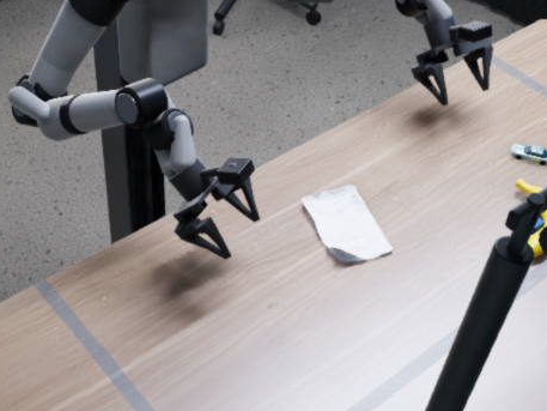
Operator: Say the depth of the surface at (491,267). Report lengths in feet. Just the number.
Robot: 1.5
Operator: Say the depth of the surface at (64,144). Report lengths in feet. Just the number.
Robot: 10.2
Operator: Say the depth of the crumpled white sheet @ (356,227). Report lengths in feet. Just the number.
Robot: 5.3
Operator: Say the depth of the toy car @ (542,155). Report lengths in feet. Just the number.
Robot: 5.8
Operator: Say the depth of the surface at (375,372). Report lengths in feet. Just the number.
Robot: 4.7
